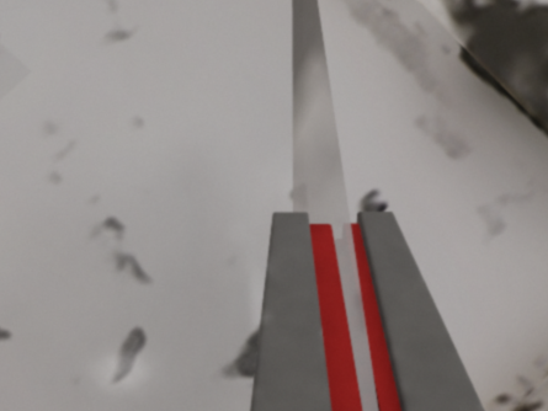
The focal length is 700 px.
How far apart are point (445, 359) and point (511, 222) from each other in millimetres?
197

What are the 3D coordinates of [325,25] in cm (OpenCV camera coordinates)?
(1.8, -6.3, 24.6)

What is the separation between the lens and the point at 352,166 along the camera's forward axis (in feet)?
0.806

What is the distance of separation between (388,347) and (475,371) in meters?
0.194

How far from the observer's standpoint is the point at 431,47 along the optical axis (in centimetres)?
25.2

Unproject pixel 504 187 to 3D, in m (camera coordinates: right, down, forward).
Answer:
(0.083, -0.006, 0.255)

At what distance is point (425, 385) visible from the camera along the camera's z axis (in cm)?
6.7

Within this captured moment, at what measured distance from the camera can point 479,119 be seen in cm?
25.4

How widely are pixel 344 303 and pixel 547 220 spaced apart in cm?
20.0

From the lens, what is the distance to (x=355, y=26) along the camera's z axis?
247 millimetres

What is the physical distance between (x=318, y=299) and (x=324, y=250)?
0.010m

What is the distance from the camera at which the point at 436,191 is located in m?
0.250

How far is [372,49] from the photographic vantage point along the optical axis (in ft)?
0.814

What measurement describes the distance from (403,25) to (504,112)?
0.158ft

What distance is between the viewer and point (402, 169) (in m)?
0.249

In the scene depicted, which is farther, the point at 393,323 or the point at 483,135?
the point at 483,135

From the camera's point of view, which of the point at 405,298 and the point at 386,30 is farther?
the point at 386,30

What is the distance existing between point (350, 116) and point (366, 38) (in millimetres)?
28

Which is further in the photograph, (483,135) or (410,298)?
(483,135)

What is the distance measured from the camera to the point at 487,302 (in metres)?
0.252

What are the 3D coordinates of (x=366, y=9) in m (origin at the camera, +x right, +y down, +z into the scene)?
(0.032, -0.069, 0.248)
